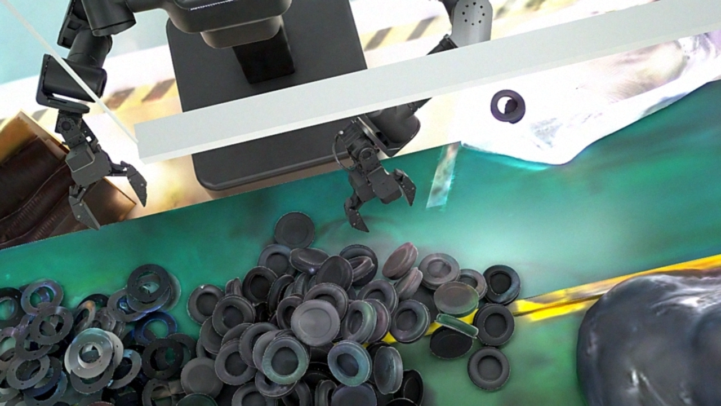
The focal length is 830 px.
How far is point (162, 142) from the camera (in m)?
1.092
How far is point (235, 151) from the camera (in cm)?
246.5
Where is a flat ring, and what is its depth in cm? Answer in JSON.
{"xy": [172, 304], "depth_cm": 192.1}
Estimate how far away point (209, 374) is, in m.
1.831
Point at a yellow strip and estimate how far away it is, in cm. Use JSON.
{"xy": [561, 298], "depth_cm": 185.8}
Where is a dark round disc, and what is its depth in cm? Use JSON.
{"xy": [301, 225], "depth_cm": 193.6}
